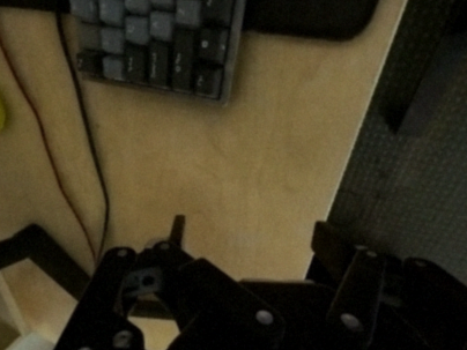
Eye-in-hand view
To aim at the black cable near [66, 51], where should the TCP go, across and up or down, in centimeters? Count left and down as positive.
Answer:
[16.6, -13.3]
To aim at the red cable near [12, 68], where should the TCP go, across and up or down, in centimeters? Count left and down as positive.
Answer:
[24.2, -12.2]
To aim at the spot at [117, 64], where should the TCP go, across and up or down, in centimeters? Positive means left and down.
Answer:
[9.9, -11.2]
